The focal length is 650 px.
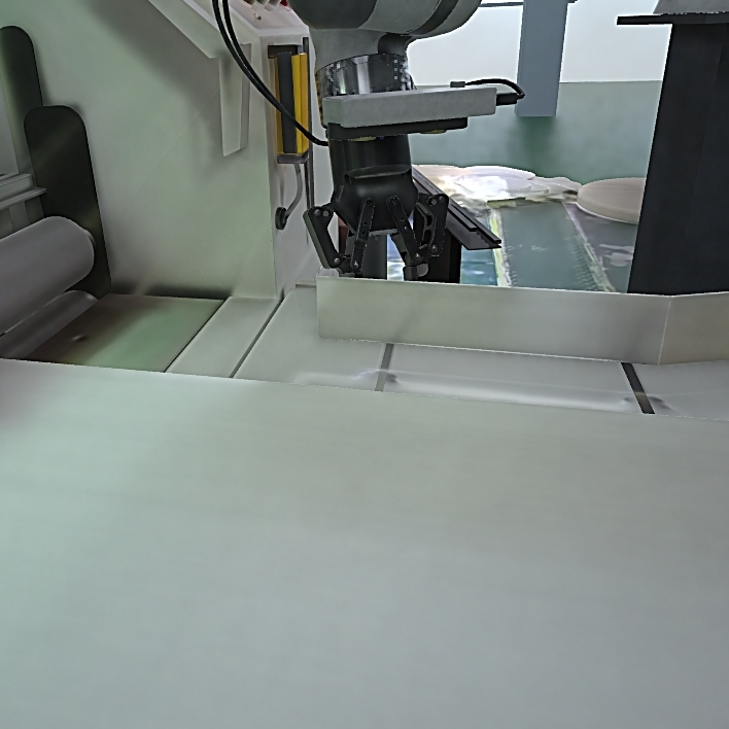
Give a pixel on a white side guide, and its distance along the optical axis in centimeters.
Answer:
(590, 335), 56.7 centimeters

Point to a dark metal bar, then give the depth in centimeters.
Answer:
[460,228], 126.5 centimeters

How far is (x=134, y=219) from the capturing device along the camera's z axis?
2.249 ft

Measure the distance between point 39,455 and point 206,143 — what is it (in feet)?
1.18

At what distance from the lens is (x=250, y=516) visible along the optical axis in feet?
1.24

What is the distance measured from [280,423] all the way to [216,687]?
20.1 centimetres

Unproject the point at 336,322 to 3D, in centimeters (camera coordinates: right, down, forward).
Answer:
(-2.7, -4.0, 60.3)

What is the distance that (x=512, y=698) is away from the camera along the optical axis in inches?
11.25

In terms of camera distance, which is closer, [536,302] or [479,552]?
[479,552]

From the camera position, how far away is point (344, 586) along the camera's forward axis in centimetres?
33.4

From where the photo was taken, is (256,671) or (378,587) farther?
(378,587)

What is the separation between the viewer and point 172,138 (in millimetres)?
636

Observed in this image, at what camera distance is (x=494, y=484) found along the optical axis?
40.5 cm

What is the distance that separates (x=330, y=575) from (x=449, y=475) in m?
0.11

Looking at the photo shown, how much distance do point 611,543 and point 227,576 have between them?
0.660 feet

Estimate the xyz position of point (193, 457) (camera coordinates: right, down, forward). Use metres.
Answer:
(-0.114, 0.061, 0.425)

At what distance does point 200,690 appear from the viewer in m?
0.28

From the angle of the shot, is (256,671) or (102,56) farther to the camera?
(102,56)

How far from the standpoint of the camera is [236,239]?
680mm
